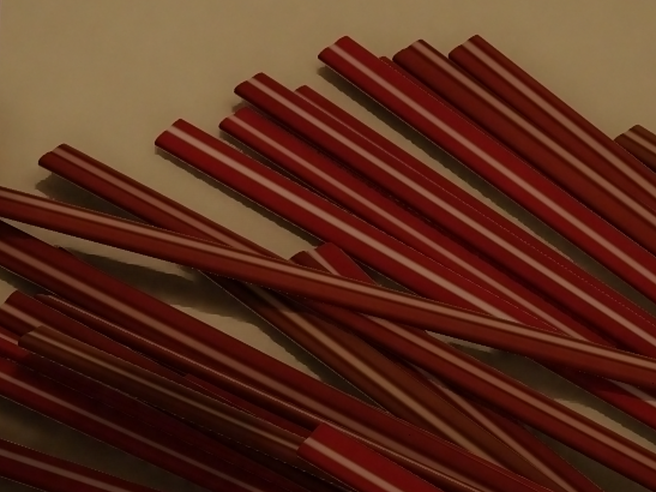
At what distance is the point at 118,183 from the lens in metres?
0.655

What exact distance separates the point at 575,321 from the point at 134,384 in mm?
66

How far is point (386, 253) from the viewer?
2.119 ft

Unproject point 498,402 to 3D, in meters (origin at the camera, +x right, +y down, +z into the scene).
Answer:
(0.023, 0.021, 0.616)

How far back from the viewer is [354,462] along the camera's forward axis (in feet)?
1.955

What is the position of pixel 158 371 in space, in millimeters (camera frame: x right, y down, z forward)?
(-23, 17, 620)

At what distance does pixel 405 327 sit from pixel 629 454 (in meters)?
0.040

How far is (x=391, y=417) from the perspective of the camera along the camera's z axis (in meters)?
0.616

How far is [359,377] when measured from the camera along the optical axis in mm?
624

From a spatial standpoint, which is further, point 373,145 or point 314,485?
point 373,145

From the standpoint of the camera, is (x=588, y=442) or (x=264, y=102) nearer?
(x=588, y=442)

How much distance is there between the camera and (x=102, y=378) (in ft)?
2.016

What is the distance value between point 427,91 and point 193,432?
86 mm

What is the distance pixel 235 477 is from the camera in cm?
60.8

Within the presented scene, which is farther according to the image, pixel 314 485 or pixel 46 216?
pixel 46 216

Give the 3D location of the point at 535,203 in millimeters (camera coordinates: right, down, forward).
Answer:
(30, -6, 653)

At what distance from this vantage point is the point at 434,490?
59.1 cm

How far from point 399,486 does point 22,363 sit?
0.064 metres

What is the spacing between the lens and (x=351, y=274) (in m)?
0.643

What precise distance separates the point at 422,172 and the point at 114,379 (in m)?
0.070
